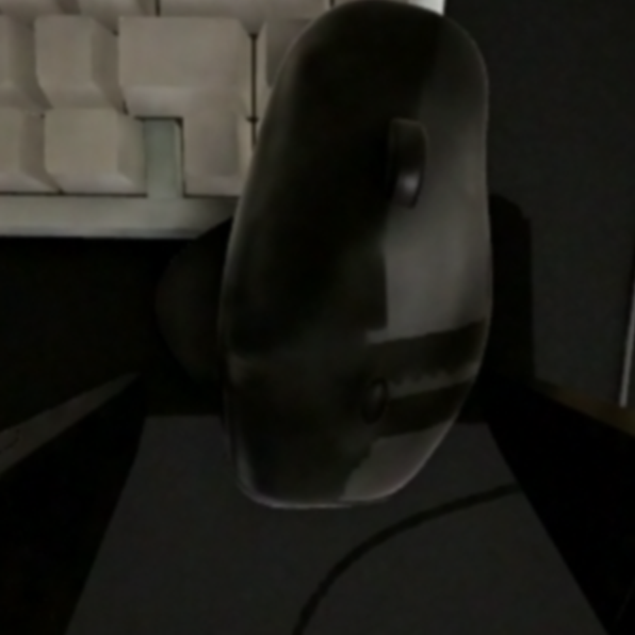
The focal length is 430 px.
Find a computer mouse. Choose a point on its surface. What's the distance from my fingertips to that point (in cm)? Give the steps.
Where the fingertips would meet: pixel (313, 390), depth ≈ 11.2 cm
Computer mouse: pixel (361, 131), depth ≈ 8.0 cm
Forward = object depth - fingertip depth = 8.0 - 11.2 = -3.2 cm
Right of the fingertips ≈ 0.6 cm
Down from the fingertips ≈ -5.1 cm
Total distance = sqrt(forward^2 + right^2 + down^2) = sqrt((-3.2)^2 + 0.6^2 + (-5.1)^2) = 6.1 cm
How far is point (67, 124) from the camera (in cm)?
10.2
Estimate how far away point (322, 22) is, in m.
0.083
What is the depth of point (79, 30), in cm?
9.8
